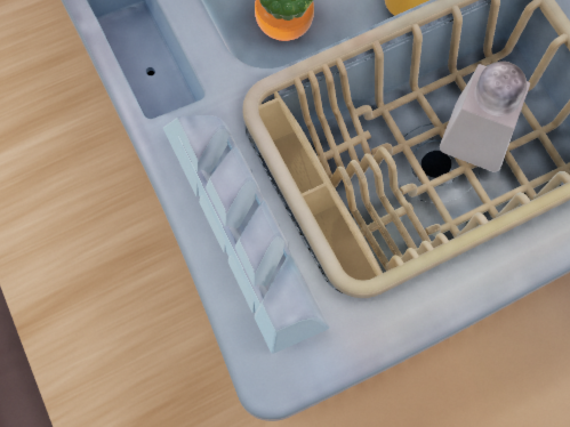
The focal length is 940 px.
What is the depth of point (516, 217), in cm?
46.5
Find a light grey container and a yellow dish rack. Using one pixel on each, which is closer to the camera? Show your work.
Light grey container: at (507, 89), depth ≈ 47.0 cm
Yellow dish rack: at (296, 180), depth ≈ 51.8 cm
Comparison: 47.0 < 51.8
Closer: light grey container
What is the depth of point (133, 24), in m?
0.562
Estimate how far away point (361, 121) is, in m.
0.555
